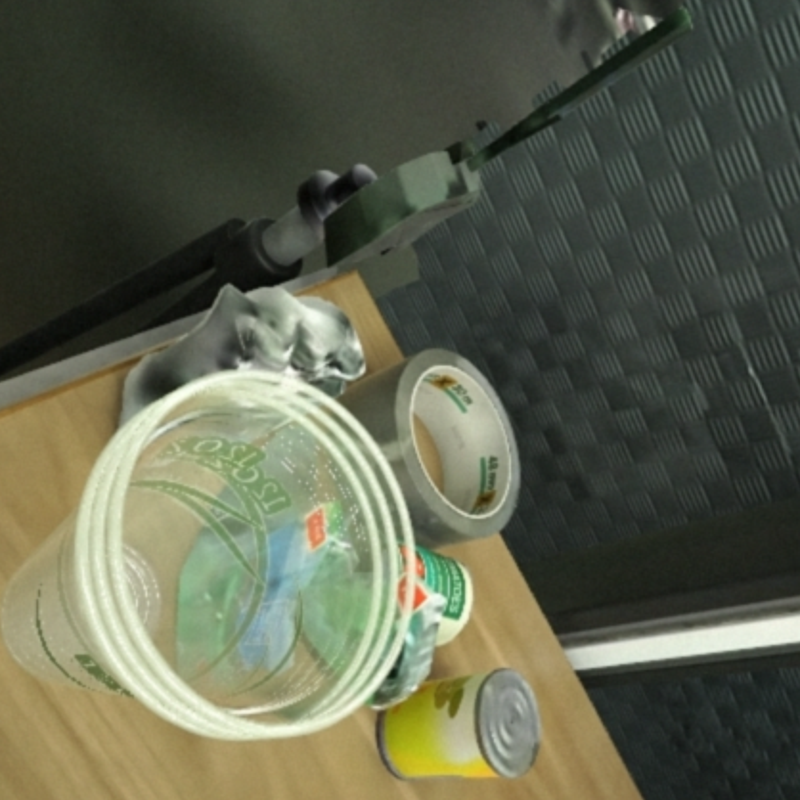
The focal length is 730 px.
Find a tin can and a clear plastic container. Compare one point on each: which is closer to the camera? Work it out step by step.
Tin can: at (508, 739), depth ≈ 32.3 cm
Clear plastic container: at (222, 615), depth ≈ 25.2 cm
Comparison: 25.2 < 32.3
Answer: clear plastic container
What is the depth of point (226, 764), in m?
0.288
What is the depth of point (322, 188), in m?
0.424
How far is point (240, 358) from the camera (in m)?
0.268
